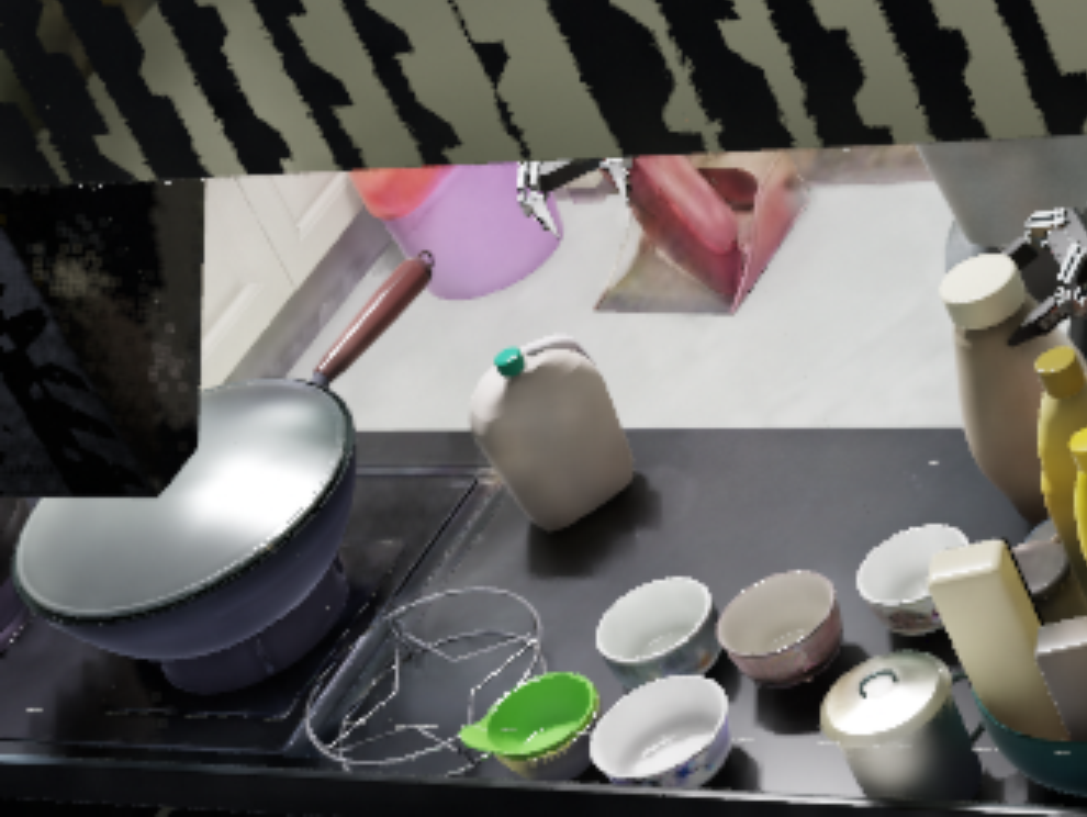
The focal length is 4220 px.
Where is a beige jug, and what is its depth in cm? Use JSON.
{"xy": [535, 400], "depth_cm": 402.9}
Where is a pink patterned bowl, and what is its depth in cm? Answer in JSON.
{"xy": [802, 614], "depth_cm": 381.1}
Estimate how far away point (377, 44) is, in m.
3.166
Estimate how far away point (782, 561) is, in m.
3.924
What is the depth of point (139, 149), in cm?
343.5
